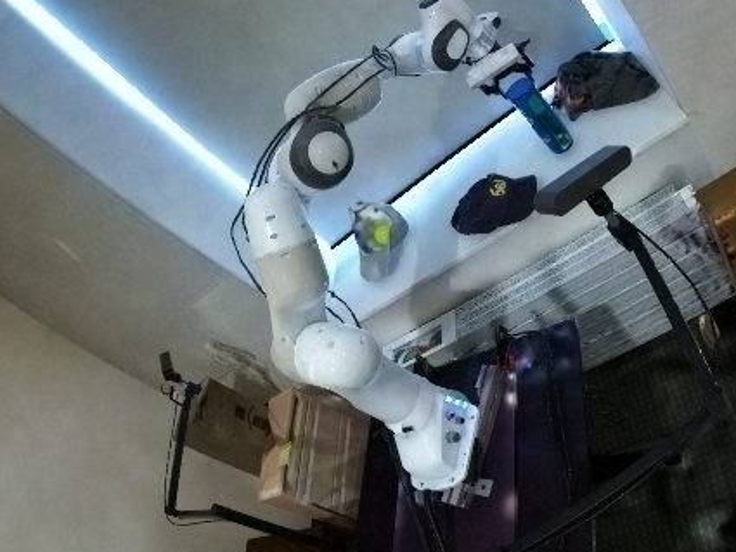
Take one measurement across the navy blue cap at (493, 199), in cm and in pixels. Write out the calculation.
True size ≈ 15.6 cm
Edge pixels: (493, 173), (493, 231)
Size in pixels = 231 − 173 = 58 px
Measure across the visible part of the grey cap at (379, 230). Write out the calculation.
True size ≈ 20.6 cm
Edge pixels: (374, 201), (387, 266)
Size in pixels = √((387 − 374)² + (266 − 201)²) = 66 px
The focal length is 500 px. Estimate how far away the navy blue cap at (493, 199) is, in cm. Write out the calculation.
Depth = focal length × true size ÷ size in pixels = 500 × 15.6 ÷ 58 = 134.5 cm
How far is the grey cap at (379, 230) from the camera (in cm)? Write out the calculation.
Depth = focal length × true size ÷ size in pixels = 500 × 20.6 ÷ 66 = 156.1 cm
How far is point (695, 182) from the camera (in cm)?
120.6
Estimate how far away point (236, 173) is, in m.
1.587
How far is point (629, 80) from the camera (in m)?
1.219
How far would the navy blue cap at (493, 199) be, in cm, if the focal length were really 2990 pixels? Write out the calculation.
Depth = focal length × true size ÷ size in pixels = 2990 × 15.6 ÷ 58 = 804.2 cm
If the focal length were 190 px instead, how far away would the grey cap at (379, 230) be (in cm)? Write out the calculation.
Depth = focal length × true size ÷ size in pixels = 190 × 20.6 ÷ 66 = 59.3 cm
